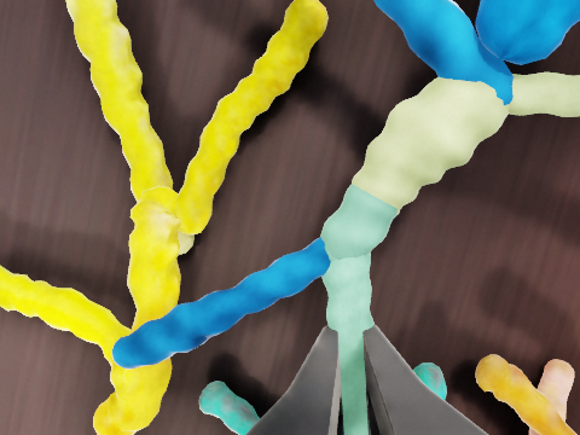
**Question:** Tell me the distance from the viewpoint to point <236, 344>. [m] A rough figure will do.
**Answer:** 0.15

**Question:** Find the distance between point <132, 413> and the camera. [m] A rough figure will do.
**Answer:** 0.13

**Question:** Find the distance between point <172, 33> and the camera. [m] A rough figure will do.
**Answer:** 0.14

